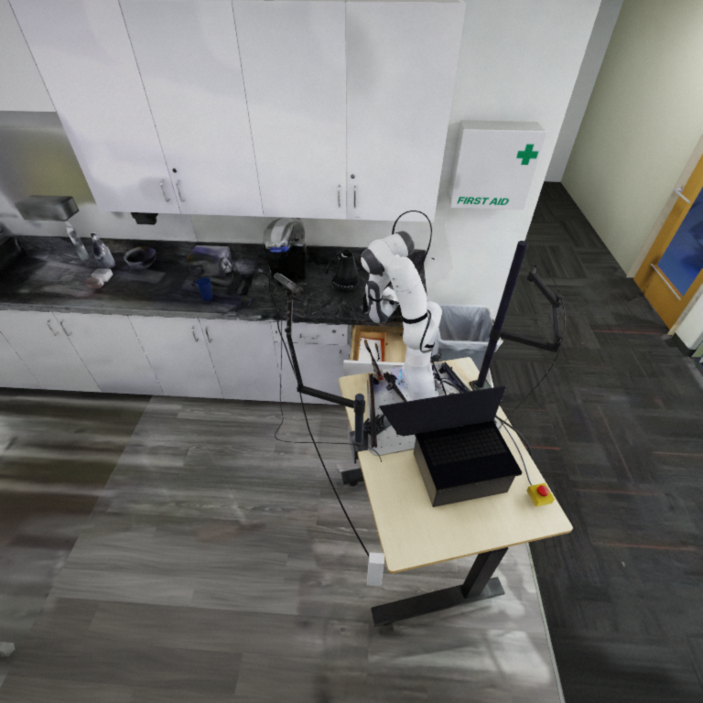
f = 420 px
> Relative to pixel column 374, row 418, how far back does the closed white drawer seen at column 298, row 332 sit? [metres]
around 0.67 metres
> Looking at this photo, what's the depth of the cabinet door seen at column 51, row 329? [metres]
around 2.56 metres
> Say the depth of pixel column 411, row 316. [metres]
around 1.65 metres
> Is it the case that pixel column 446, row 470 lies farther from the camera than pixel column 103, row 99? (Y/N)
N
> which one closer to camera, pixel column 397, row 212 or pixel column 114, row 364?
pixel column 397, row 212
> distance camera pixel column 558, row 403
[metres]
around 3.06 metres
